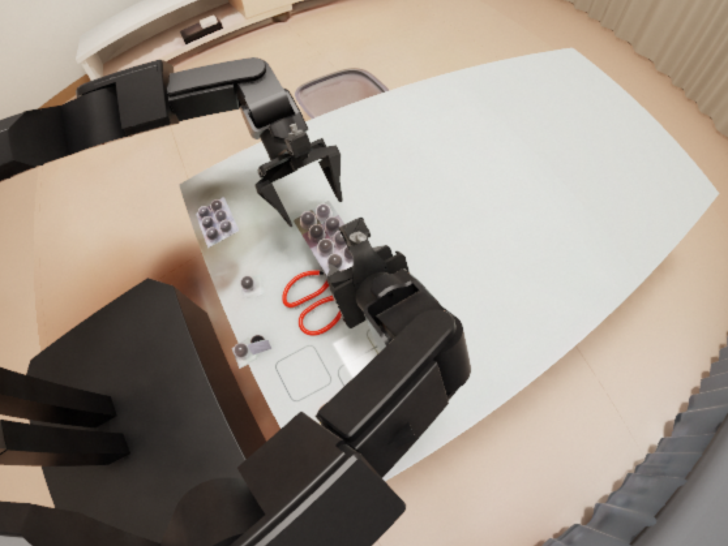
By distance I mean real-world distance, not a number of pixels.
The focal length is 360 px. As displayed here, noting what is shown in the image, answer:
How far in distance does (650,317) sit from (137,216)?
190.2 centimetres

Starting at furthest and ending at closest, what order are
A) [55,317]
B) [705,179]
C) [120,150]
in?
[120,150], [55,317], [705,179]

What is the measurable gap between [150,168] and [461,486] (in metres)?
1.58

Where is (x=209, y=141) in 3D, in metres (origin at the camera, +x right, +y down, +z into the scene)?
(-0.630, -0.539, 1.318)

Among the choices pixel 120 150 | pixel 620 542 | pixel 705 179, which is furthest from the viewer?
pixel 120 150

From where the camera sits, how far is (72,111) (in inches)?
15.35

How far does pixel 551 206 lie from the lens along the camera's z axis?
2.155 feet

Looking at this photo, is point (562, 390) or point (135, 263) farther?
point (135, 263)

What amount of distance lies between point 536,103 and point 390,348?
0.82 metres

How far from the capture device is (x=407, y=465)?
1.556 ft

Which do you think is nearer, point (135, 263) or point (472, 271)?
point (472, 271)

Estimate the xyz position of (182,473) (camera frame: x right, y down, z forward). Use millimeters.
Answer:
(-385, 413, 607)

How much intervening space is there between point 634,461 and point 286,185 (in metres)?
1.24

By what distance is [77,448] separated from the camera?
463 millimetres

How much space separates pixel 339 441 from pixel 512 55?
2020 mm

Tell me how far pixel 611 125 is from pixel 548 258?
53.6 centimetres

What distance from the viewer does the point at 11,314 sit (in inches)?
40.30

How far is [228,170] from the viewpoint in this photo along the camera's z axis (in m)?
0.71

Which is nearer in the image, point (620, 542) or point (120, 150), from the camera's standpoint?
point (620, 542)

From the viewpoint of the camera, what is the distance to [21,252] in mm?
1148

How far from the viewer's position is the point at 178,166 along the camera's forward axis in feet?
4.17

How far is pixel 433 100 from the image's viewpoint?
0.78 metres

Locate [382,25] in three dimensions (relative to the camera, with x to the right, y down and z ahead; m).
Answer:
(0.093, -1.374, 1.680)
